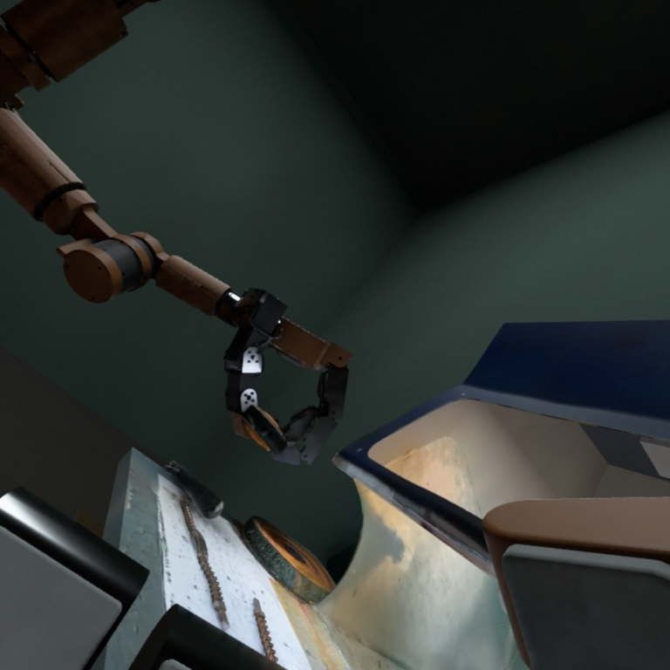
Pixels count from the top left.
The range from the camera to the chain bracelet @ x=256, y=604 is 310 mm.
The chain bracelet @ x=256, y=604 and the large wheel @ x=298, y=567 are 136 mm apart.
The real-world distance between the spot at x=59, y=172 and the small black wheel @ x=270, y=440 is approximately 404 mm.
